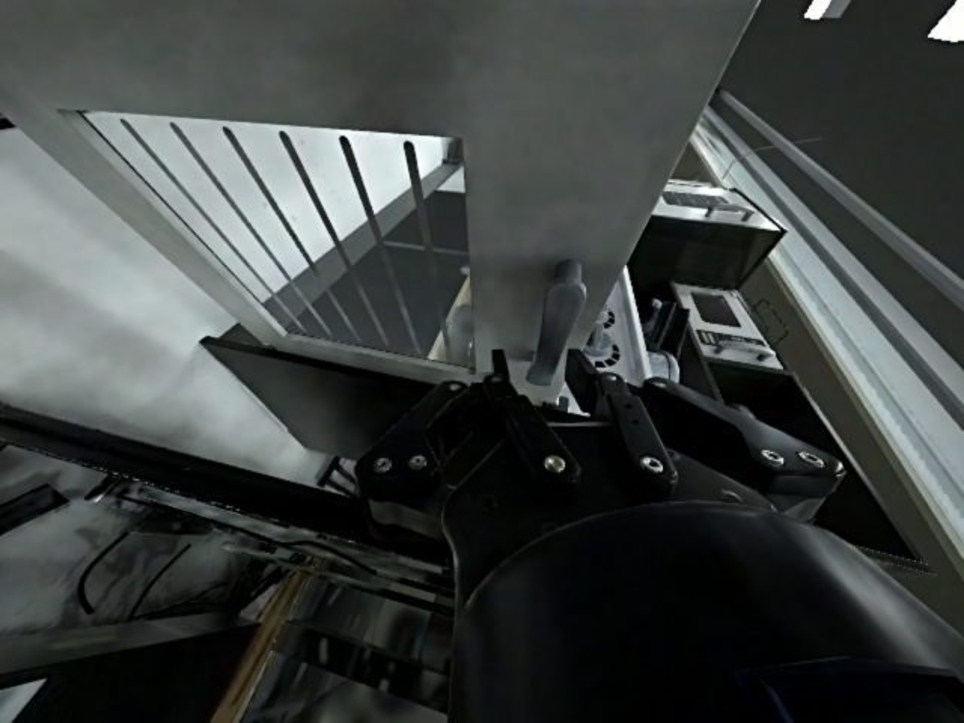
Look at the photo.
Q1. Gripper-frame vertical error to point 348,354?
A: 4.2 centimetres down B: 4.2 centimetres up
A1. A

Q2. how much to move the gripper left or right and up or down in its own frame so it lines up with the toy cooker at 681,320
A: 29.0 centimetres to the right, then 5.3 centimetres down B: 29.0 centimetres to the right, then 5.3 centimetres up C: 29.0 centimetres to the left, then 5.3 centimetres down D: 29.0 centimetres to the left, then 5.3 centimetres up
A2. A

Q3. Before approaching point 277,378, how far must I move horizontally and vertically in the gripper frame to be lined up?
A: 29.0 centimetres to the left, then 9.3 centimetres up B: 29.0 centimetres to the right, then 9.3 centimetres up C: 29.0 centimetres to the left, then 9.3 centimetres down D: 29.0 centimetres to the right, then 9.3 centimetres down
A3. C

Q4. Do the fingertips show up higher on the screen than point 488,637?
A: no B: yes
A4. B

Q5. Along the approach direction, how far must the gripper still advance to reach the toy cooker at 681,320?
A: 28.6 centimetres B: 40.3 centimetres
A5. A

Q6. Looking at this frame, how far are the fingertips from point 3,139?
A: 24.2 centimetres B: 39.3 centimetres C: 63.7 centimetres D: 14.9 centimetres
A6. B

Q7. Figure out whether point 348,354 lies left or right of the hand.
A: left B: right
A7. A

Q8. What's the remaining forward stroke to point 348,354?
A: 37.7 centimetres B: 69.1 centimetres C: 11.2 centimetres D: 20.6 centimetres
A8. C

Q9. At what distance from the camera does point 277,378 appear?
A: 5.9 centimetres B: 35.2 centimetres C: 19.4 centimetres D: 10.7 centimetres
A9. B

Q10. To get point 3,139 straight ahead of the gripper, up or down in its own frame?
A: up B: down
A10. A

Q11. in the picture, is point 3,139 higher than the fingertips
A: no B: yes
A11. B

